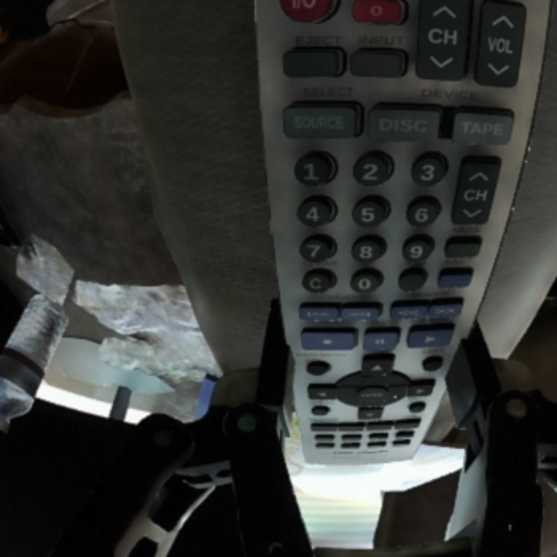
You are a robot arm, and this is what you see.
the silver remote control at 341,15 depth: 4.6 centimetres
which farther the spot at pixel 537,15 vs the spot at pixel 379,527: the spot at pixel 379,527
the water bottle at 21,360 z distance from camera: 40.2 centimetres
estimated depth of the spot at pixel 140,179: 30.1 centimetres
